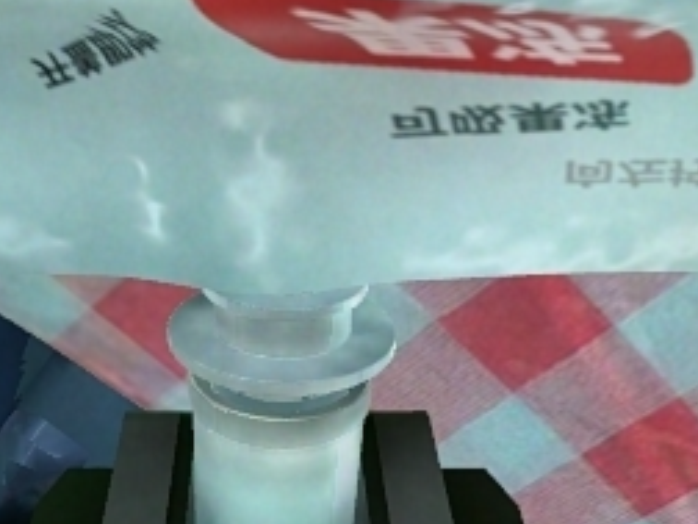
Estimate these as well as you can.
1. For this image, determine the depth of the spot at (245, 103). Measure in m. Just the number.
0.068
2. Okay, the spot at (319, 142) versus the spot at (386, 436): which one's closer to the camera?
spot at (319, 142)
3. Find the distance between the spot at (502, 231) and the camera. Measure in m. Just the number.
0.082
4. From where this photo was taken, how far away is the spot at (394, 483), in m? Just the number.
0.091
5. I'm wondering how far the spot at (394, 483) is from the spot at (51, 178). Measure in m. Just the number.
0.037
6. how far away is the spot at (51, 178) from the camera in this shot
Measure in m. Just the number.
0.077
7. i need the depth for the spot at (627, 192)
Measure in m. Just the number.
0.084
